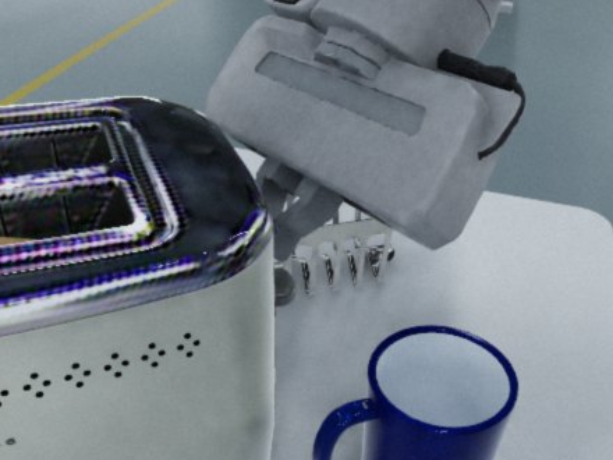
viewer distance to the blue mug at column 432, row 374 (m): 0.380
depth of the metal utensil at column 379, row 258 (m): 0.560
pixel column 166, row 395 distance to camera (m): 0.282
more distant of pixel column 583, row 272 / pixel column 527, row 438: pixel column 583, row 272
